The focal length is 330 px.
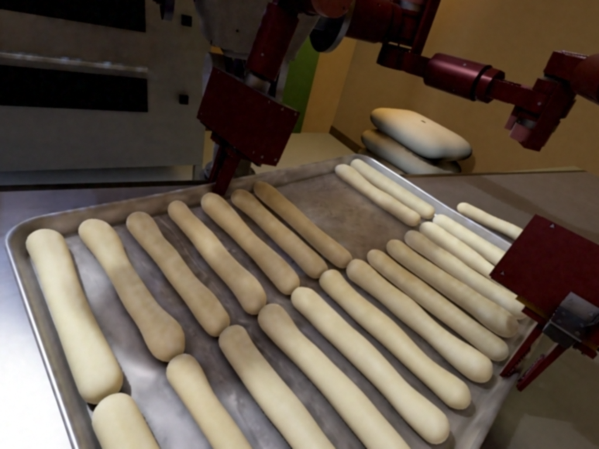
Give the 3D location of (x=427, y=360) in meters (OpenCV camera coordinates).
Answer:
(0.141, 0.149, 0.366)

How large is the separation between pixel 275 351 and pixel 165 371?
109mm

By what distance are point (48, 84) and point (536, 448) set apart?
1.995m

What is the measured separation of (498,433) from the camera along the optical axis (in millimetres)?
349

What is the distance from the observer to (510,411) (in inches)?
14.72

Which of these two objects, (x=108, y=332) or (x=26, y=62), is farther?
(x=26, y=62)

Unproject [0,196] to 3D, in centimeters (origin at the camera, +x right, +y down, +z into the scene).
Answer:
(-41.4, -3.8, 46.1)

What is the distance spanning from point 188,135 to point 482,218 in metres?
1.709

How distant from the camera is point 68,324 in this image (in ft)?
0.980

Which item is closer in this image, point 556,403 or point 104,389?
point 104,389

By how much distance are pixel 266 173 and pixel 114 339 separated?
0.363 meters

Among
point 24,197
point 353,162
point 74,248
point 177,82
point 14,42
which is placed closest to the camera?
point 74,248

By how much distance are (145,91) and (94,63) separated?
0.823ft

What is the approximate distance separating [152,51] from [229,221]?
1.557 meters

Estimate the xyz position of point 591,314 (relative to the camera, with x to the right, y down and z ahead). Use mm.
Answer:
(281, 86, 320)

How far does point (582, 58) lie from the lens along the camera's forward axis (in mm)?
501

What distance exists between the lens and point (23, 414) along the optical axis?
267 millimetres

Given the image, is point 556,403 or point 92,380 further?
point 556,403

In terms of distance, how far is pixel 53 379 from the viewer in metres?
0.258

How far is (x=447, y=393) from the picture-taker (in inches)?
13.47

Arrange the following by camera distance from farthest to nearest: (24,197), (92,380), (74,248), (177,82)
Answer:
(177,82)
(24,197)
(74,248)
(92,380)

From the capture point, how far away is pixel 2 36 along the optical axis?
134.3cm

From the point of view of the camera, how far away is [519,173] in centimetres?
112.3
